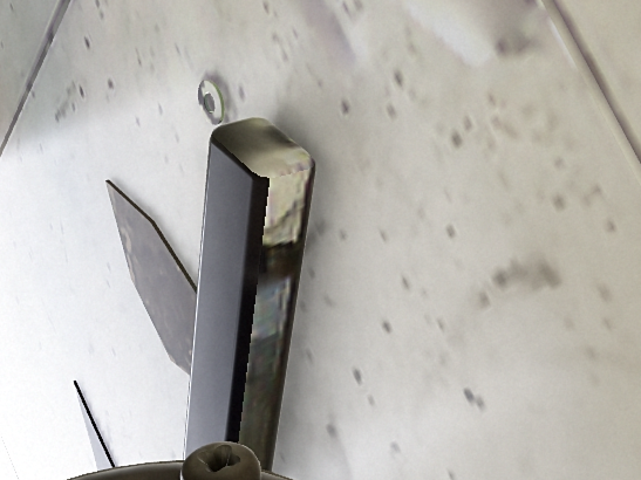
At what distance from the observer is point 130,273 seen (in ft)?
1.632

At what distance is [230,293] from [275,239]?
0.029m

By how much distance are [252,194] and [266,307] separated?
43 millimetres

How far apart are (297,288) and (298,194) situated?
39mm

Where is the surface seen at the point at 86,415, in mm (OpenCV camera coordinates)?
(-121, 91, 599)

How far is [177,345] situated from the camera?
47.8 cm

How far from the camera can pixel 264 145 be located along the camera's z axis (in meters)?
0.353

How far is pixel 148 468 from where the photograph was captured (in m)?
0.125

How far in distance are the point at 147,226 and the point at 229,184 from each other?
12.2cm

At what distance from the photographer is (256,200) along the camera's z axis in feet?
1.138

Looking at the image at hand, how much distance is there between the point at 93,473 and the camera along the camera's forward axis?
125mm

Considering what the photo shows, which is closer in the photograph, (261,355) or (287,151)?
(287,151)

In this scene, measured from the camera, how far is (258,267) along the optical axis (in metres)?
0.360

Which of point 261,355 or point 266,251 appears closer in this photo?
point 266,251

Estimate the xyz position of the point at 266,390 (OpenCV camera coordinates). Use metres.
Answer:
(-0.018, 0.052, 0.396)

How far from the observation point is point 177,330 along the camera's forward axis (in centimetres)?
47.3
